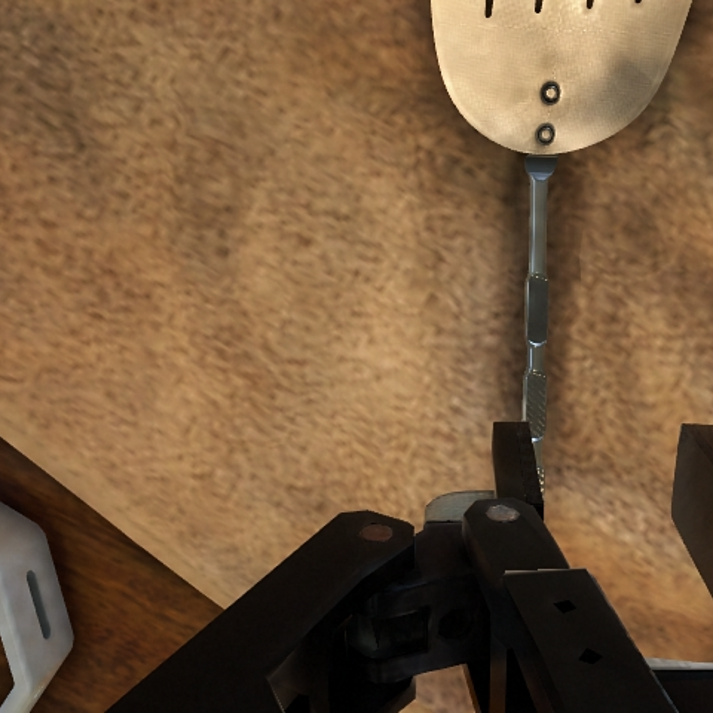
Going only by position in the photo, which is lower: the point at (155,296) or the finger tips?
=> The finger tips
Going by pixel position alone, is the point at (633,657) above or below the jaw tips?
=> Below
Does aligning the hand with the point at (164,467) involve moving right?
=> No
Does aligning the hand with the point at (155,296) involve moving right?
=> No
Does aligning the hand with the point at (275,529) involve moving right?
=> No
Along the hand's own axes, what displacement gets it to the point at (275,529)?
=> 8.2 cm to the left / 4.8 cm down / 6.8 cm forward
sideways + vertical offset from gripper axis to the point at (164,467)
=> 11.4 cm to the left / 3.0 cm down
